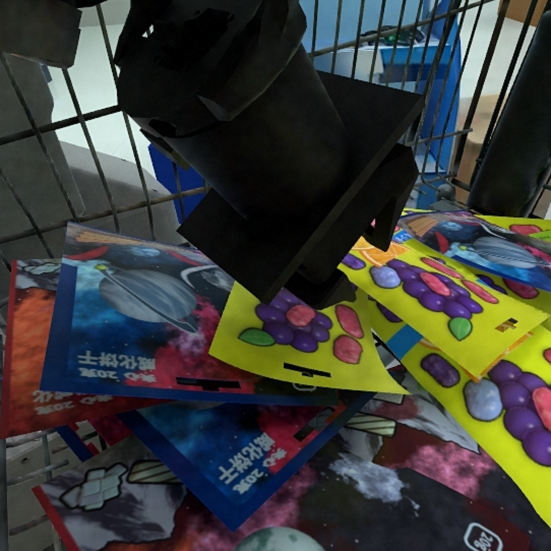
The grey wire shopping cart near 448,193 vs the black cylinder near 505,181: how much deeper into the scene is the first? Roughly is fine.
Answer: 14 cm.
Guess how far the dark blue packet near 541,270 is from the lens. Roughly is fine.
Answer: 31 cm.
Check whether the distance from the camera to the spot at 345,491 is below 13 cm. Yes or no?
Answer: No.
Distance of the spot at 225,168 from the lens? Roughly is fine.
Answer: 14 cm.
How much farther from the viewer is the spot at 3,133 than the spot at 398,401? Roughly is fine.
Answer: 19 cm.
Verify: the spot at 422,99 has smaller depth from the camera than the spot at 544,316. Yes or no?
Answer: Yes.
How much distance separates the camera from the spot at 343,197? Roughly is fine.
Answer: 16 cm.
